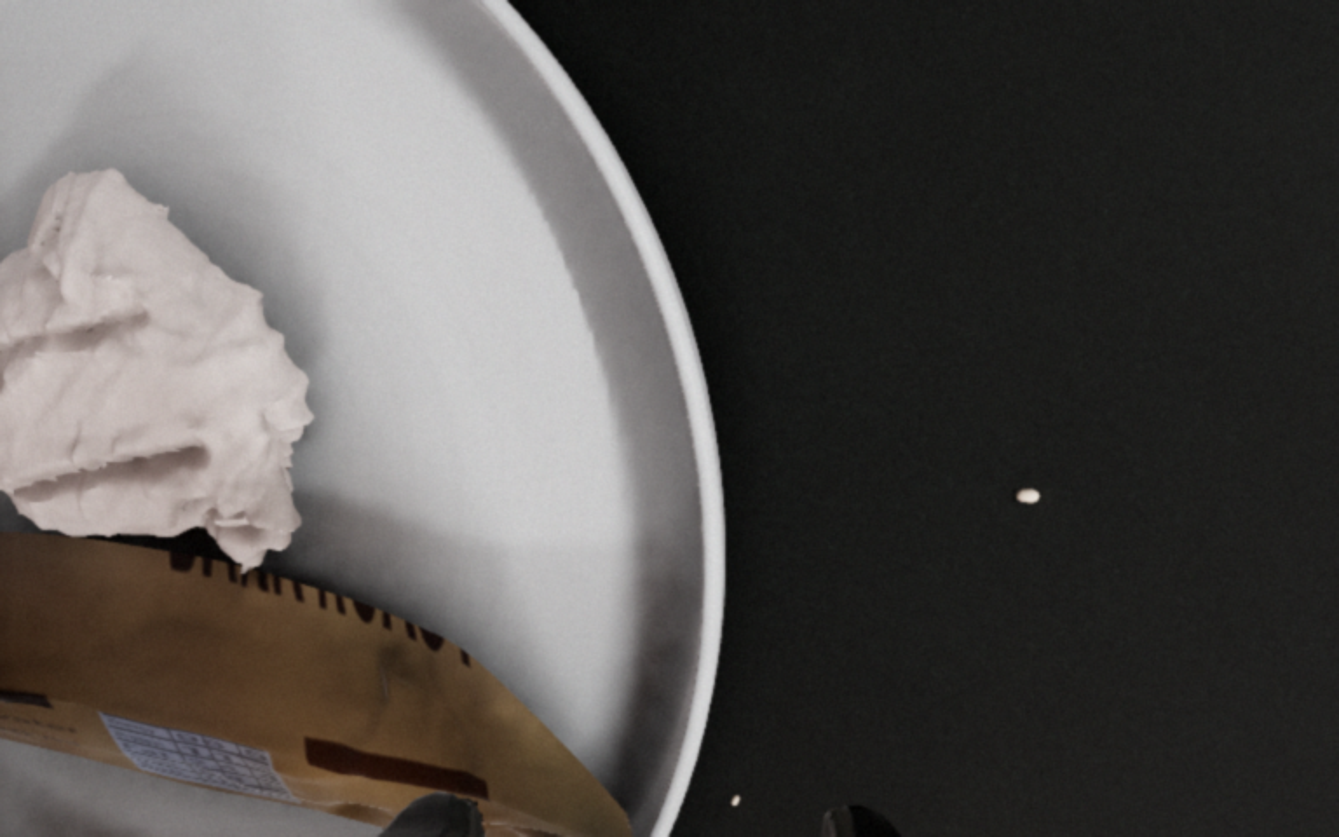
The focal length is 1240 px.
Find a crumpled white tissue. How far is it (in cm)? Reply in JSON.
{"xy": [128, 342], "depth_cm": 16.6}
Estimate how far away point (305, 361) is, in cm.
18.3
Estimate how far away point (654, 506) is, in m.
0.167
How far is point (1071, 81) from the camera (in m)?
0.141
